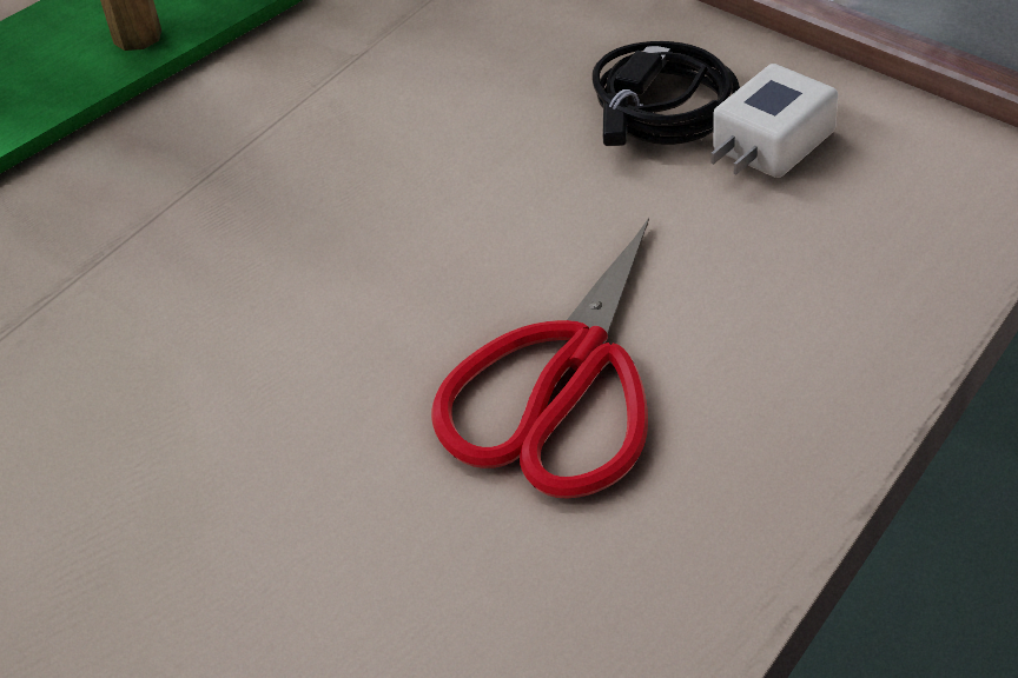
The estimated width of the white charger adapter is 54 mm.
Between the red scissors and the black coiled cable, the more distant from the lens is the black coiled cable.
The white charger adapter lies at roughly 721 mm from the camera.
